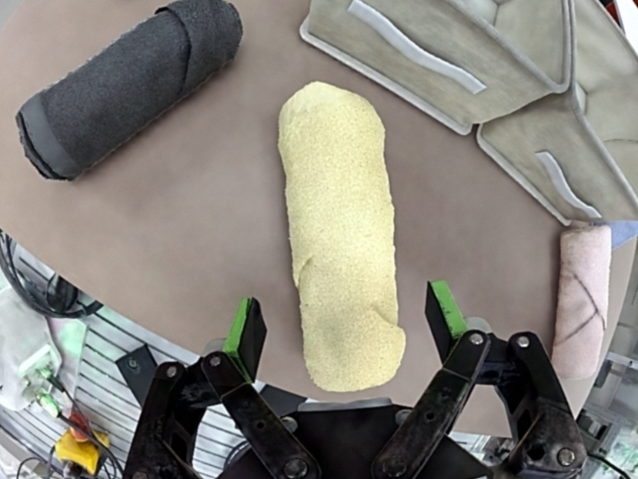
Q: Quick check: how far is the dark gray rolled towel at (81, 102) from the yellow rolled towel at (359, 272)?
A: 23.7 centimetres
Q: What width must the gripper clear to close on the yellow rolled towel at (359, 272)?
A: 7.6 centimetres
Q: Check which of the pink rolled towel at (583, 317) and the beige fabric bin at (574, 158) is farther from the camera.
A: The pink rolled towel
